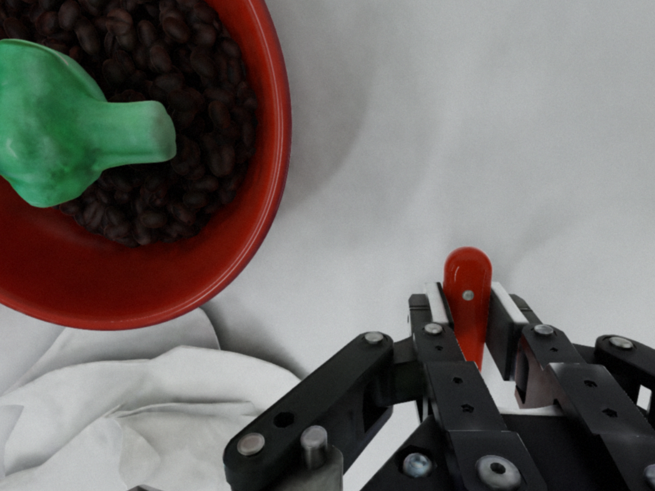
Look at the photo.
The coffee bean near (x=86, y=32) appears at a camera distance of 15.5 centimeters.
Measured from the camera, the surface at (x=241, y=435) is 8.4 centimeters away.
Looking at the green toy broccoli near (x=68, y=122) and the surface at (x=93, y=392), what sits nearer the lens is the green toy broccoli near (x=68, y=122).
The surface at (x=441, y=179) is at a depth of 18.2 centimeters.
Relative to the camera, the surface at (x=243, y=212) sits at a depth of 16.9 centimeters.
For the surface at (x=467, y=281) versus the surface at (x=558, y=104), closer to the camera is the surface at (x=467, y=281).
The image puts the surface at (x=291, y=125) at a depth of 12.8 centimeters.
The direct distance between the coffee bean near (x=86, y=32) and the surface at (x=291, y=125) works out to 9.7 centimeters.
